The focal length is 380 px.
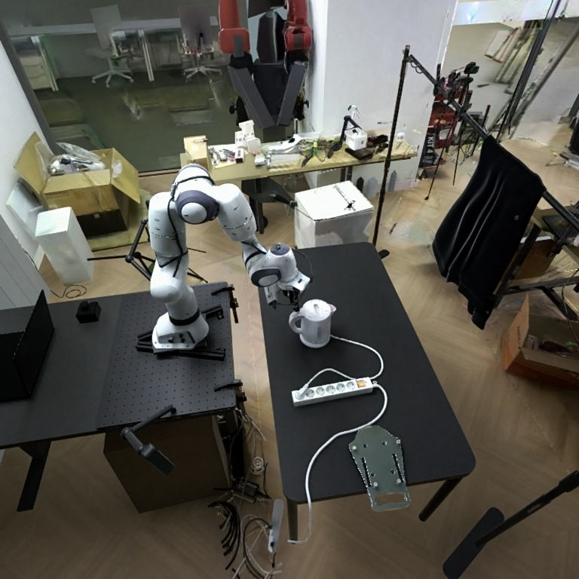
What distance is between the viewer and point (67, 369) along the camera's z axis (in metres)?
1.525

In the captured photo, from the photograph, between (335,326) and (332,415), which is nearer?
(332,415)

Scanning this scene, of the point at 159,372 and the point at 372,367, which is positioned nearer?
the point at 159,372

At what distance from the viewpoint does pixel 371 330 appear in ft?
5.822

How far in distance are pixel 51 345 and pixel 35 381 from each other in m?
0.180

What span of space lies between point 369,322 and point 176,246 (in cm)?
99.4

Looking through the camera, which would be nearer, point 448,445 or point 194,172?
point 194,172

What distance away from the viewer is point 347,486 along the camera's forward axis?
1.307 metres

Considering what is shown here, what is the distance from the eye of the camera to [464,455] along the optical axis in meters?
1.371

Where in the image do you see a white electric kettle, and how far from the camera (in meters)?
(314,321), 1.594 meters

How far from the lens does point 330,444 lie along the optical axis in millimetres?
1409

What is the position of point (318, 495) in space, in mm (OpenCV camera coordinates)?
(98, 693, 1289)

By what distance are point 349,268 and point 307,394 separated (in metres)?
0.802

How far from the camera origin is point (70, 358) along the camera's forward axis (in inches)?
61.43

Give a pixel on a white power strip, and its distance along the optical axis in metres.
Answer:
(364, 383), 1.544 metres

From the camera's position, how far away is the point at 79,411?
1394 mm

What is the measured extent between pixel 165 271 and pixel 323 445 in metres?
0.833

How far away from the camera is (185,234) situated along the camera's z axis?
1217 mm

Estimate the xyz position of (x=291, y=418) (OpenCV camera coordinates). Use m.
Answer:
(0.007, 0.497, 1.483)
